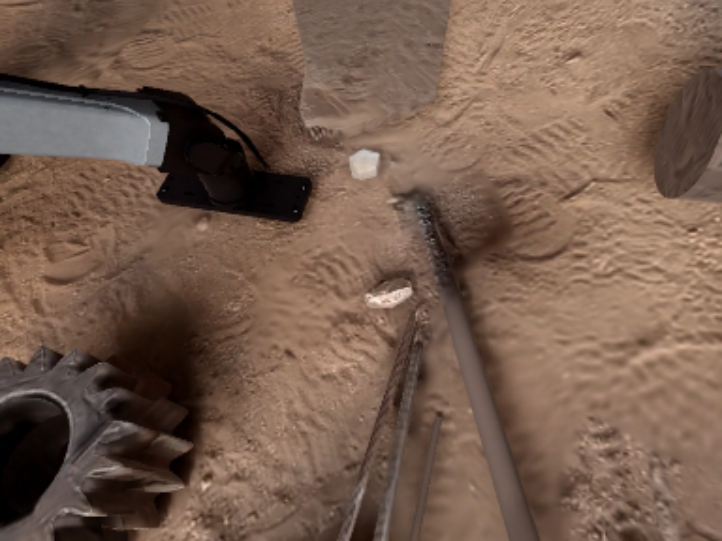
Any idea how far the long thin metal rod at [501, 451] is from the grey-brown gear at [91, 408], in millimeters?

317

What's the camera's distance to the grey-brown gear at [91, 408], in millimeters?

321

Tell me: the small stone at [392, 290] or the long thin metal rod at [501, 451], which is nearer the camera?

long thin metal rod

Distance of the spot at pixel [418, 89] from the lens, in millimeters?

603

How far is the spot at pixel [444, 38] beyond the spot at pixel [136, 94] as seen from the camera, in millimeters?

239

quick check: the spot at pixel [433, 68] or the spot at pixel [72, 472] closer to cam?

spot at pixel [72, 472]

